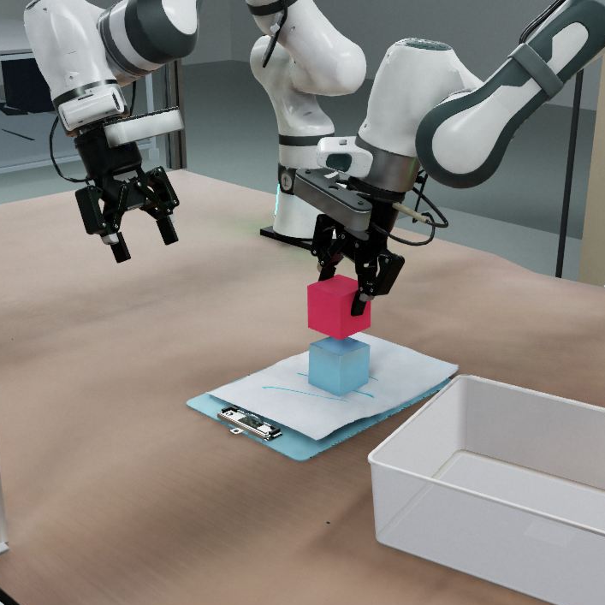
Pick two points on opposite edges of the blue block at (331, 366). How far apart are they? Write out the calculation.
True size ≈ 8.3 cm
Opposite edges: (309, 365), (368, 368)
Size in the image = √((368 − 309)² + (368 − 365)²) = 59 px
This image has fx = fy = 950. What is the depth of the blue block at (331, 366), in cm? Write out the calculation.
Depth = focal length × true size ÷ size in the image = 950 × 8.3 ÷ 59 = 133.6 cm
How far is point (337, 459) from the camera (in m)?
1.152
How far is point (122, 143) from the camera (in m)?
1.155
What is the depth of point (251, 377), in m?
1.345
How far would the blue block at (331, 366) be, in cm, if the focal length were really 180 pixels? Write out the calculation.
Depth = focal length × true size ÷ size in the image = 180 × 8.3 ÷ 59 = 25.3 cm
